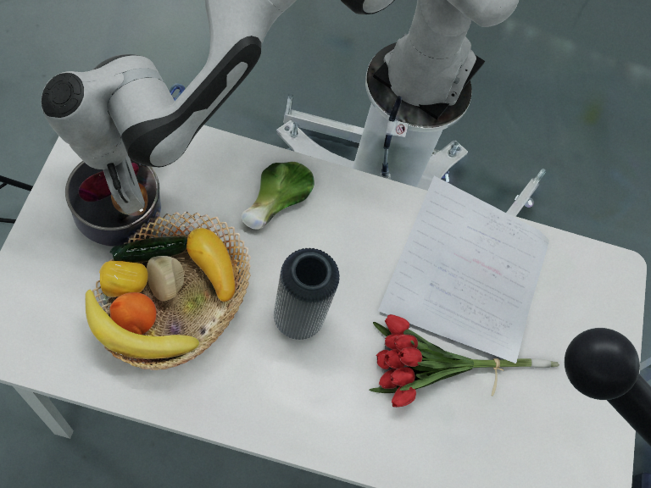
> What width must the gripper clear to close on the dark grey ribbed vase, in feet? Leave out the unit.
0.3
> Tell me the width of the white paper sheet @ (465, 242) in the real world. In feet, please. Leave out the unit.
0.9
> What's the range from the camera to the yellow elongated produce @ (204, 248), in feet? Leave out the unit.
4.5
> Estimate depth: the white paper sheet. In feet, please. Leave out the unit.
5.0
